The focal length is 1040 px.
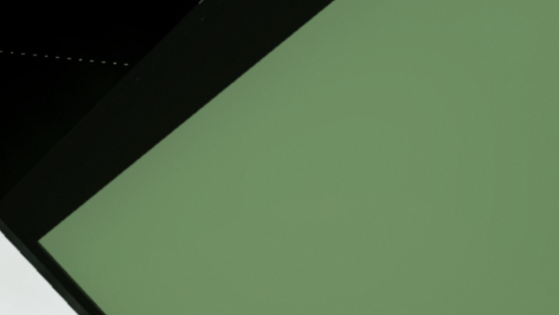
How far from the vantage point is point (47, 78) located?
272.3 cm

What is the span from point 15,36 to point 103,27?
0.318 meters

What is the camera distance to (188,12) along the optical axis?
91.56 inches

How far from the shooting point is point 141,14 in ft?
7.895

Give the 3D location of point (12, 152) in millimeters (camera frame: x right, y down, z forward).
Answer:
(-767, -15, 3005)

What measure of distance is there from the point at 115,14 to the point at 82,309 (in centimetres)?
121.5

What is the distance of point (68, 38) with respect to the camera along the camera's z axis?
8.491 ft

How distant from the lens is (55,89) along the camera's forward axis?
2734 mm

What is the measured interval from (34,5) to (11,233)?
37.82 inches

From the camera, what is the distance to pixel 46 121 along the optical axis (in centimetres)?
283.4

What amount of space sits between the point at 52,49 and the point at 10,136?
17.02 inches

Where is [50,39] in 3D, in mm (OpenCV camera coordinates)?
(-576, -296, 2626)

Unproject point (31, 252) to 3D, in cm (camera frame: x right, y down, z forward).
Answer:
(-78.1, 30.0, 329.2)

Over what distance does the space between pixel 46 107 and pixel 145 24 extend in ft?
1.705

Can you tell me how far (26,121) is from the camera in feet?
9.454

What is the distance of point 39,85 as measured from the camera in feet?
9.050

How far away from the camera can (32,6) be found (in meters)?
2.586
